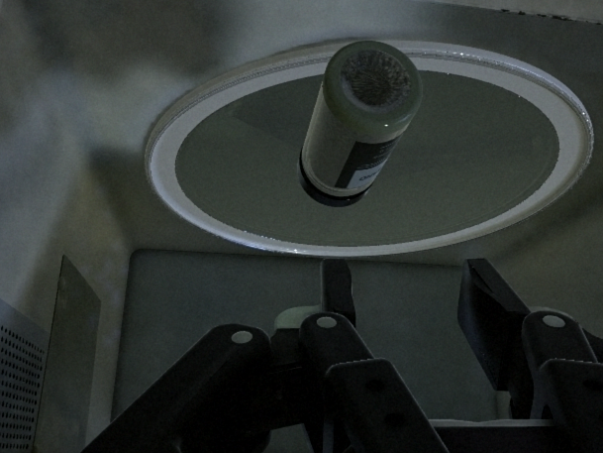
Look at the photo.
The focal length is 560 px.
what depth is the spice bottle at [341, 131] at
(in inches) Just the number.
9.7
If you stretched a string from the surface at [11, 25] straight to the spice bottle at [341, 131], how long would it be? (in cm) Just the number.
13.4
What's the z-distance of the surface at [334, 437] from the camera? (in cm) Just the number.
9.8
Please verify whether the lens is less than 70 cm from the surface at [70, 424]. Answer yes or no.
yes
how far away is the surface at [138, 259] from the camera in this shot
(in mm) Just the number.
519
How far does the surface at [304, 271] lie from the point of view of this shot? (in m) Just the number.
0.539
